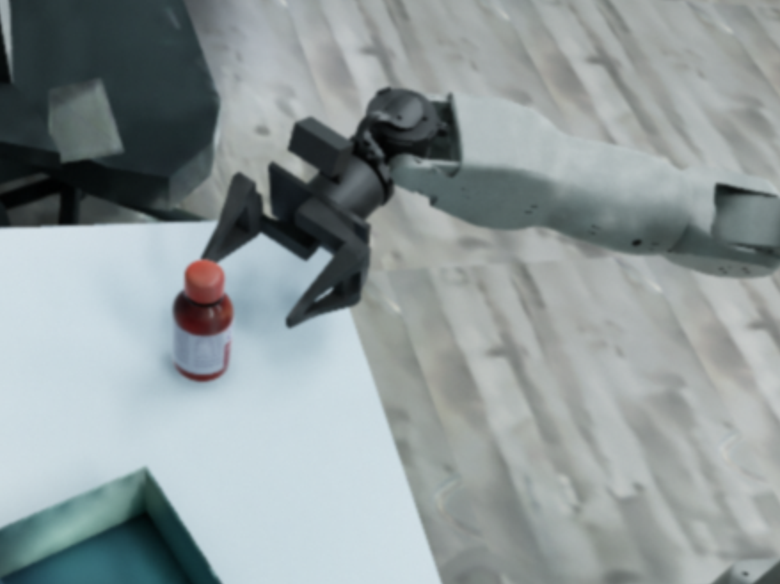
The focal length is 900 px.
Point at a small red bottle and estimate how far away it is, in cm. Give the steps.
Location: (198, 347)
Endpoints: (172, 335), (232, 335)
Size in the image = 232 − 172 = 60 px
Real size ≈ 4.6 cm
Distance from the camera = focal length × real size ÷ size in the image = 900 × 4.6 ÷ 60 = 69.0 cm
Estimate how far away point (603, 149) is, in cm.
90.1
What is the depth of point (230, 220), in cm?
73.9
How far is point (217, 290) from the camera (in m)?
0.678
